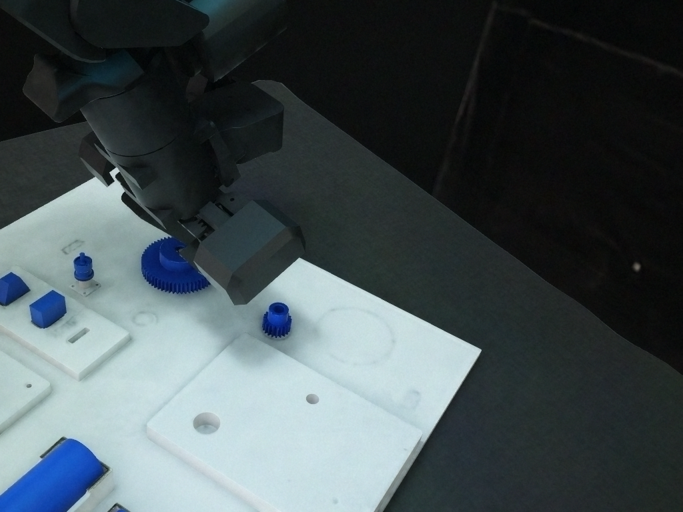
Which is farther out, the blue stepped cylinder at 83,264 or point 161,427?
the blue stepped cylinder at 83,264
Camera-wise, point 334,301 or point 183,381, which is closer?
point 183,381
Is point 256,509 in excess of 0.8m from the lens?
nope
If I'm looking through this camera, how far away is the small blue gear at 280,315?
0.54m
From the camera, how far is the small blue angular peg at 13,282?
0.52m
